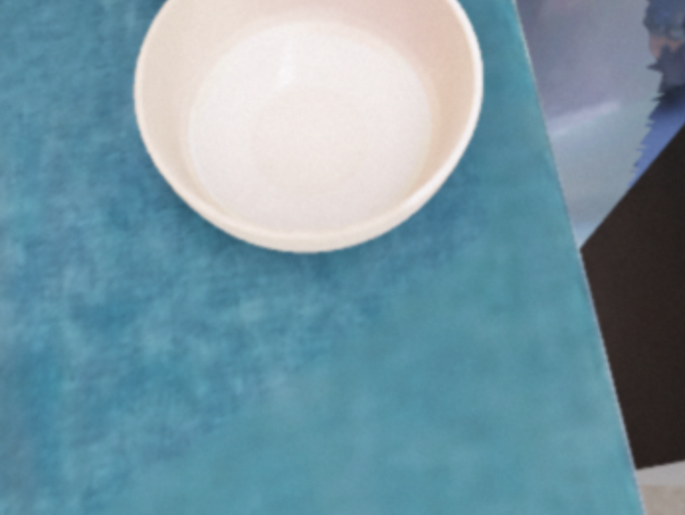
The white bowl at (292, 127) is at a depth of 326 mm.
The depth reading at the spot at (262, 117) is 328 mm.
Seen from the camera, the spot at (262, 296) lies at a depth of 314 mm.
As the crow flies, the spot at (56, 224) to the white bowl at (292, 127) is 100 mm.
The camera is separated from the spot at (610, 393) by 305 mm.
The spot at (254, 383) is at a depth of 304 mm.
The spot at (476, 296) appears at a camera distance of 314 mm.
